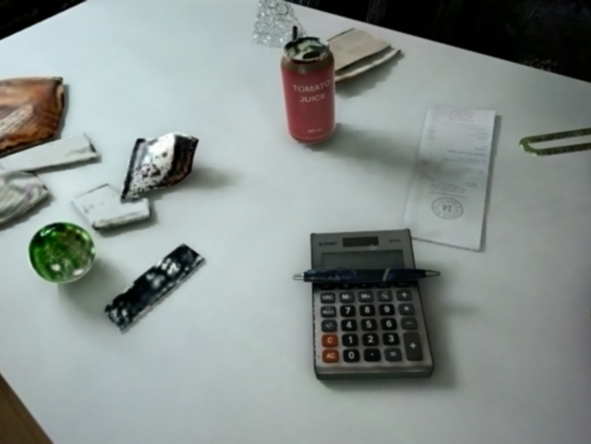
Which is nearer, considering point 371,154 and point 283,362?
point 283,362

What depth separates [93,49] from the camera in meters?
0.82

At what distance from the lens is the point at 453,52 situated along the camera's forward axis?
70.4 cm

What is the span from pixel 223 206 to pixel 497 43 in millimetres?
831

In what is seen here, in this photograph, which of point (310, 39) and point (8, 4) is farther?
point (8, 4)

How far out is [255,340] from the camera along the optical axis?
0.40 m

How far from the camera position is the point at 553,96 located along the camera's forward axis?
606 millimetres

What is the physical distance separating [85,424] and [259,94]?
0.50 metres

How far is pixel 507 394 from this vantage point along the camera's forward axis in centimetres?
35.5

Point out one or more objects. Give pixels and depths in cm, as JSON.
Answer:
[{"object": "dark flat strip", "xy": [144, 285], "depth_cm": 45.2}, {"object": "till receipt", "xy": [459, 213], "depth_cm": 48.1}, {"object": "brown-orange angular slab", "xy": [7, 125], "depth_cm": 64.5}, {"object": "calculator", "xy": [396, 333], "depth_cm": 37.9}, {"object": "narrow flat white strip", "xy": [77, 146], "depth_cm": 61.5}, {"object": "flat beige sheet", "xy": [353, 56], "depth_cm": 68.2}]

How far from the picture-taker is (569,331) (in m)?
0.39

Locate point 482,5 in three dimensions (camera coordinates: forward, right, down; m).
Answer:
(1.011, 0.439, -0.509)

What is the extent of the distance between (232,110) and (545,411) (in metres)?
0.53

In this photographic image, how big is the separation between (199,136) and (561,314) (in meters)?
0.49

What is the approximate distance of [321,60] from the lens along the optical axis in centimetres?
49.7

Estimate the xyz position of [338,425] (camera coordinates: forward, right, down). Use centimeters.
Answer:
(35.1, 3.5, 16.6)

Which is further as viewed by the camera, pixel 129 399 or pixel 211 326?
pixel 211 326

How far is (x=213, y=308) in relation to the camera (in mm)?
431
